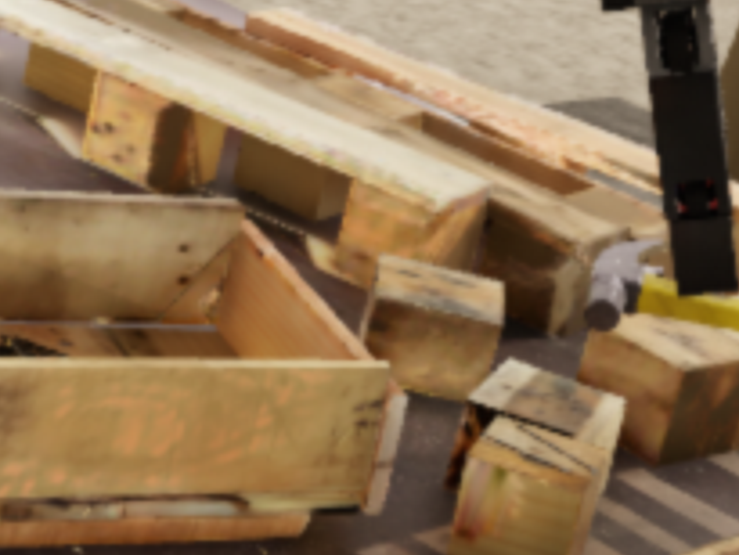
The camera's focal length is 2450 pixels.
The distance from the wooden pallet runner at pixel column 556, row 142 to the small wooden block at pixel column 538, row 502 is 0.68 metres.
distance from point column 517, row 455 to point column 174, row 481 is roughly 0.22 metres
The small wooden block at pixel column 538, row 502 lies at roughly 1.53 metres from the camera.
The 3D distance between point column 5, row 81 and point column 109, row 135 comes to 0.20 metres.
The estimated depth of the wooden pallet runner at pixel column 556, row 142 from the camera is 2.16 metres.
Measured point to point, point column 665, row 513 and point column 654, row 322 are 0.17 metres apart.
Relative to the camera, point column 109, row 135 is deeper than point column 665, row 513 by 0.37 metres.
